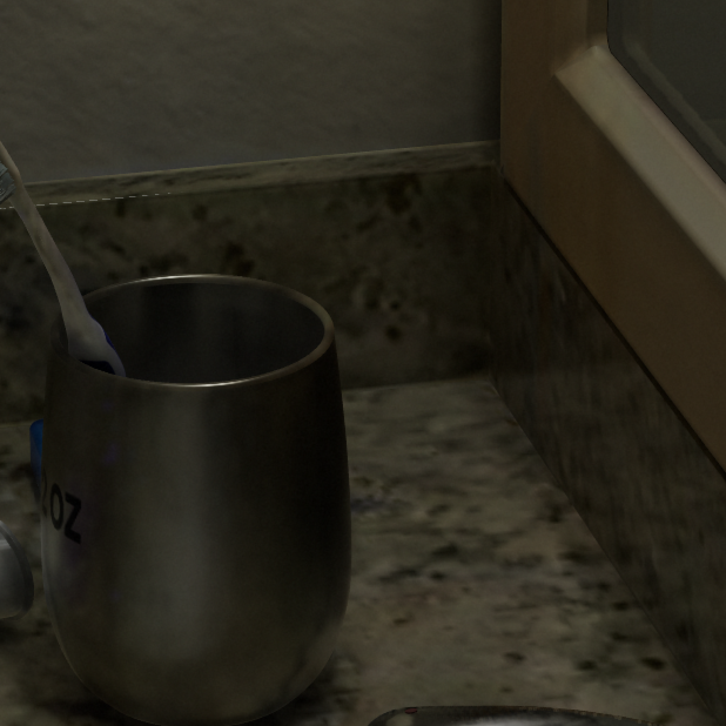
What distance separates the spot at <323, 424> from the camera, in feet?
3.9
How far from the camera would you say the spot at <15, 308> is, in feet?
4.6
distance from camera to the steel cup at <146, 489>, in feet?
3.9
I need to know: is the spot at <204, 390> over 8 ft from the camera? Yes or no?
No.
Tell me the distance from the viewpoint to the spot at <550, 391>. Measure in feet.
4.5
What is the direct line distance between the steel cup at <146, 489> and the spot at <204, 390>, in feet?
0.1
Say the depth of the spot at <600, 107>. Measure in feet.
4.2
